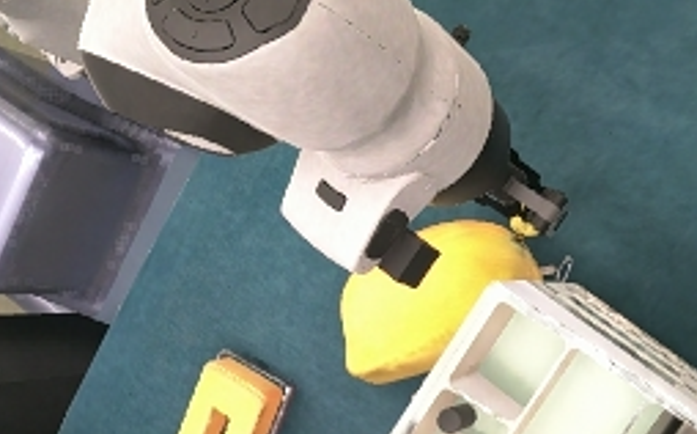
1. How far away from the viewer does point 654,388 sit, in centimetres?
Around 44.3 cm
2. What is the distance between the camera and point 476,108, in centimetres?
Around 44.4 cm
3. How far does the camera sit from point 152,201, in centimetres?
Around 107.9 cm
4. how much further is point 621,100 than point 369,108 from the cam
Use centimetres.
Around 30.7 cm
5. depth of point 237,127
Use centimetres.
Around 41.0 cm
6. Report the depth value at point 360,201. Use centimetres.
Around 45.5 cm
